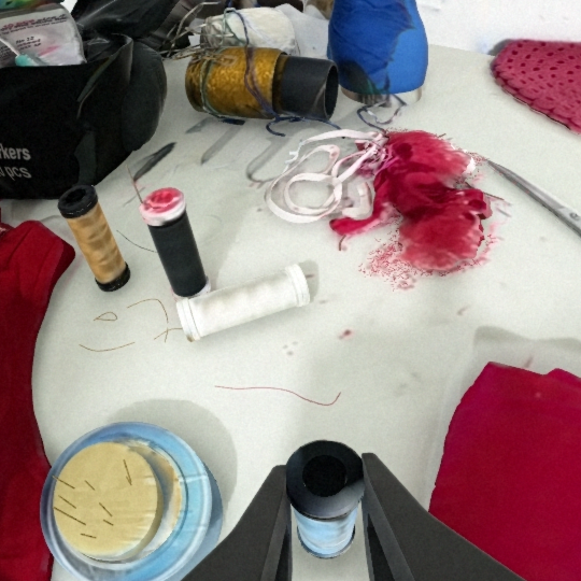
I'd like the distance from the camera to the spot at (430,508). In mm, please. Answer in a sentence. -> The range from the camera to the spot at (430,508) is 129 millimetres.
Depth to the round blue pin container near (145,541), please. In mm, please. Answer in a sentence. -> The estimated depth of the round blue pin container near (145,541) from the camera is 131 millimetres.
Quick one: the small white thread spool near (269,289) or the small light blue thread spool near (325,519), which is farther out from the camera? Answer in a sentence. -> Out of the small light blue thread spool near (325,519) and the small white thread spool near (269,289), the one further from the camera is the small white thread spool.
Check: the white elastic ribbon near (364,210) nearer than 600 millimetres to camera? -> yes
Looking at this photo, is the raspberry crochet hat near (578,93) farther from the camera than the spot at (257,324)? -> yes
